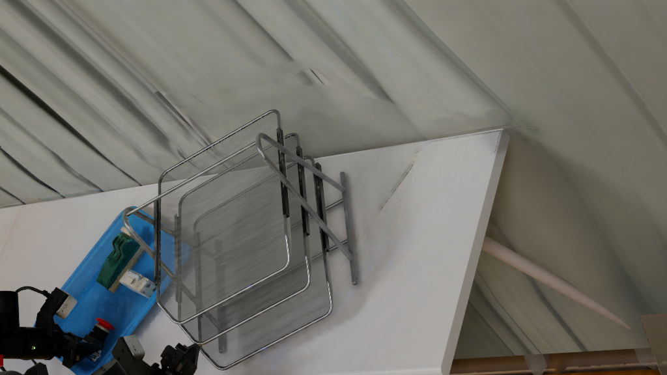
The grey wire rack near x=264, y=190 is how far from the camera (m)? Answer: Around 2.78 metres.
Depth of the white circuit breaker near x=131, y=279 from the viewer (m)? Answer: Around 3.01 metres.
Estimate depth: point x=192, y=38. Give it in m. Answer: Around 2.78 metres.
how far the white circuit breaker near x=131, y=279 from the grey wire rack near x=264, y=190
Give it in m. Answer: Around 0.38 metres.
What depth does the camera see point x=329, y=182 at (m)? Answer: Around 2.85 metres.
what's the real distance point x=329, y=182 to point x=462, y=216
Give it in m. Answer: Around 0.28 metres.
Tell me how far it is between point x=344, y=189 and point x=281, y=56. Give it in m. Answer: Around 0.27 metres.
